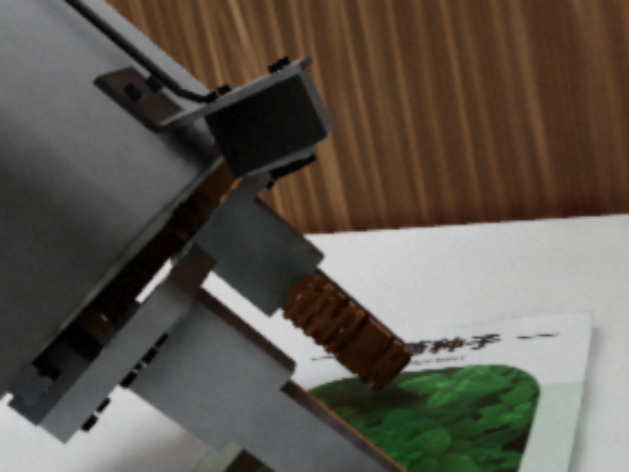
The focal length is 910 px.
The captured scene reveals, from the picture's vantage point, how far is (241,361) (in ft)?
0.61

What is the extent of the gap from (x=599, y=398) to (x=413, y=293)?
0.13 metres

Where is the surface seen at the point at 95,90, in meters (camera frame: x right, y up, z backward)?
(-0.047, 0.031, -0.203)

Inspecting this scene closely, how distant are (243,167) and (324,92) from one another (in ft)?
0.99

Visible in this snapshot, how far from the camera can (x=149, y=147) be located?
199 mm

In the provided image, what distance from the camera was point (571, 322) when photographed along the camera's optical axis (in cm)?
29.2

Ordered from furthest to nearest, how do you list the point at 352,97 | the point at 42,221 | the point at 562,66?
the point at 352,97 > the point at 562,66 > the point at 42,221

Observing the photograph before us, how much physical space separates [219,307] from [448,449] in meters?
0.08

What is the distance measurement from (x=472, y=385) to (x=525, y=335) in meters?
0.04

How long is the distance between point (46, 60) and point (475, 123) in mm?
294

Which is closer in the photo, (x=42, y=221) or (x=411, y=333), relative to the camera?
(x=42, y=221)

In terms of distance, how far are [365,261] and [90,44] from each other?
9.19 inches

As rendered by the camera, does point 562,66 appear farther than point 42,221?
Yes

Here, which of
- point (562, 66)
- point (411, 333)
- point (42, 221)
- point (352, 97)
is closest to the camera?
point (42, 221)

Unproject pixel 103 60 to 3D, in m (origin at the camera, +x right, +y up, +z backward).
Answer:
(-0.050, 0.042, -0.226)

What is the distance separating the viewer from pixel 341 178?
51.5 cm

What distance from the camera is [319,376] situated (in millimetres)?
304

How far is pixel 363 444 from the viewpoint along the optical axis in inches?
7.71

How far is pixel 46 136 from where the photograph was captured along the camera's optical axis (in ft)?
0.54

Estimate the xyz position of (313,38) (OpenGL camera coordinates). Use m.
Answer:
(0.000, 0.107, -0.497)

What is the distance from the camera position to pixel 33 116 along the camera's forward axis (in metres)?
0.17

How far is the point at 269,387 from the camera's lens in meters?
0.19
